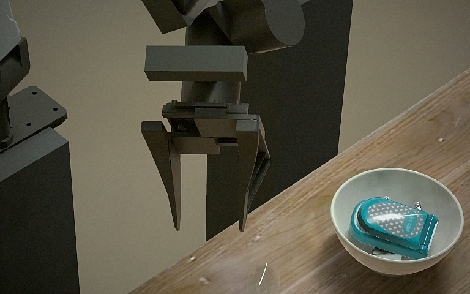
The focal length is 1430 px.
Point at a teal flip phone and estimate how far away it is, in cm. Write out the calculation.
Pixel: (372, 223)
Endpoints: (351, 213), (432, 239)
Apparent size = √((432 - 351)² + (239 - 213)²) = 85 px
True size ≈ 8.9 cm
Distance = focal length × true size / apparent size = 1430 × 8.9 / 85 = 149.7 cm
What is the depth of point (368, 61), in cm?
317.3
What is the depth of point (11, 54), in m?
1.58
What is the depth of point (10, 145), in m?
1.66
